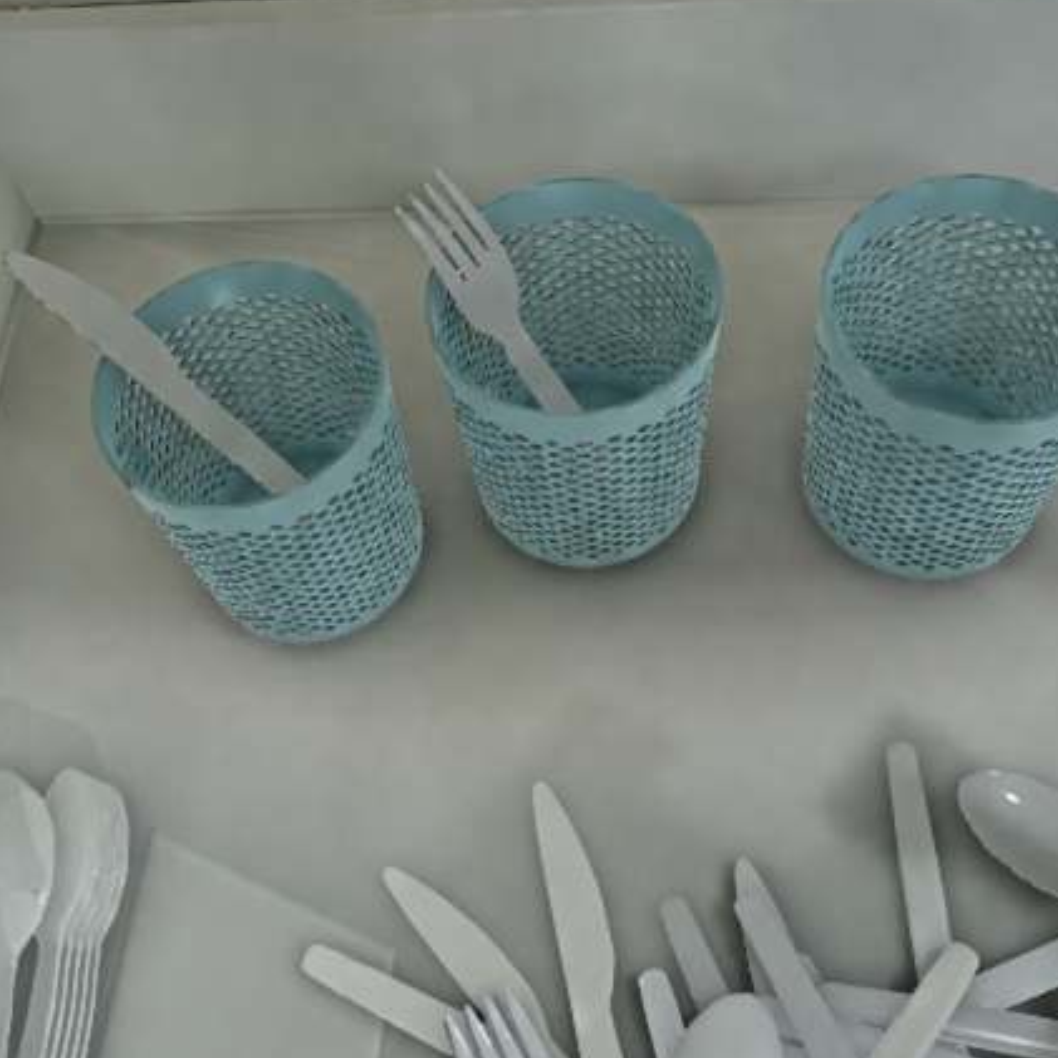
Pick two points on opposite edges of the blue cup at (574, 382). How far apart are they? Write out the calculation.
Physical size ~ 13.4 cm
Edges: (574, 178), (574, 564)
Size in the image = 564 - 178 = 386 px
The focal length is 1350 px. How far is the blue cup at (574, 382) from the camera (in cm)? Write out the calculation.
Depth = focal length * physical size / size in the image = 1350 * 13.4 / 386 = 46.9 cm
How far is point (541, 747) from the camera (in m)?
0.46
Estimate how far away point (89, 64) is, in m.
0.52
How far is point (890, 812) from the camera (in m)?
0.43
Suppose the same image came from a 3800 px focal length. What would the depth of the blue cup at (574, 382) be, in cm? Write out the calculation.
Depth = focal length * physical size / size in the image = 3800 * 13.4 / 386 = 131.9 cm
